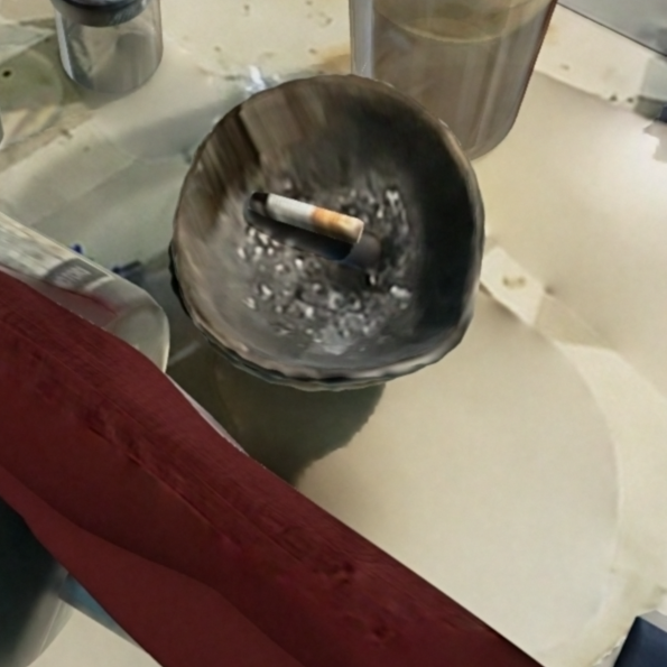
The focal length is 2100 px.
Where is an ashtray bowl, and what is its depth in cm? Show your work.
Location: (403, 176)
Edges: (176, 206), (484, 249)
Size in the image = √((484 − 176)² + (249 − 206)²) = 311 px
True size ≈ 10.0 cm
Distance from the camera = focal length × true size ÷ size in the image = 2100 × 10.0 ÷ 311 = 67.5 cm
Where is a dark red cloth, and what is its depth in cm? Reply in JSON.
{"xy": [92, 410], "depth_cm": 52.3}
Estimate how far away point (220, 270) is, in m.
0.696
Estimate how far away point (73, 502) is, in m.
0.518
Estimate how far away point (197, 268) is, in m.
0.687
